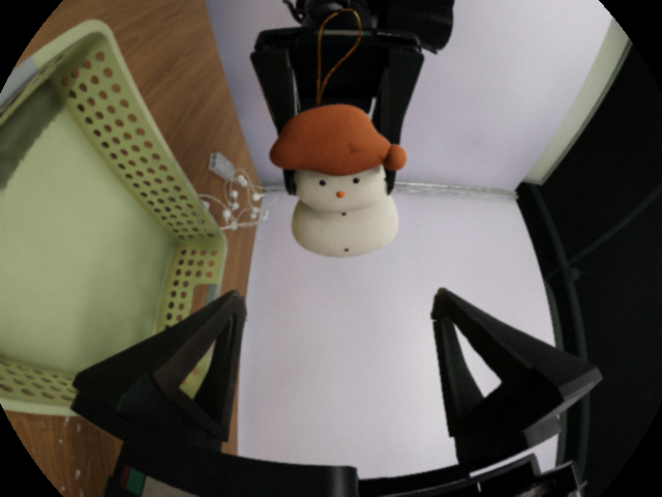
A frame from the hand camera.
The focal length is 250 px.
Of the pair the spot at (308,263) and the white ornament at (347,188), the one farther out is the spot at (308,263).
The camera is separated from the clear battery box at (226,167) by 43.5 cm.
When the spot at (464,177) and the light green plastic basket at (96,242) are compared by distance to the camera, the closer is the light green plastic basket at (96,242).
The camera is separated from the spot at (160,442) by 3.0 cm.
